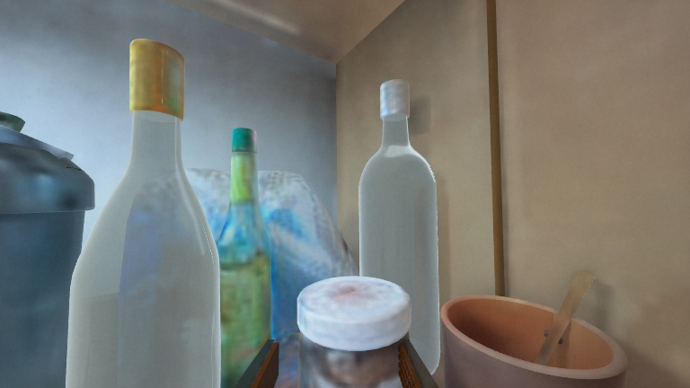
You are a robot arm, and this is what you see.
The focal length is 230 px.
How far should you strafe to line up with the spoon at (566, 315) (inches)? Positive means right. -> +6.4
Before approaching the spot at (322, 289), how far must I move horizontally and vertically to be lined up (inches)? Count right and down as positive. -> -0.5, -1.1
From the camera's perspective on the wrist, up or down to point at the spoon at (566, 315)? -> up
Figure out the distance from the fingertips to the spot at (405, 99). Use inches. -> 9.7
how far the spot at (495, 321) from gripper fingers
Use inches. -> 5.5
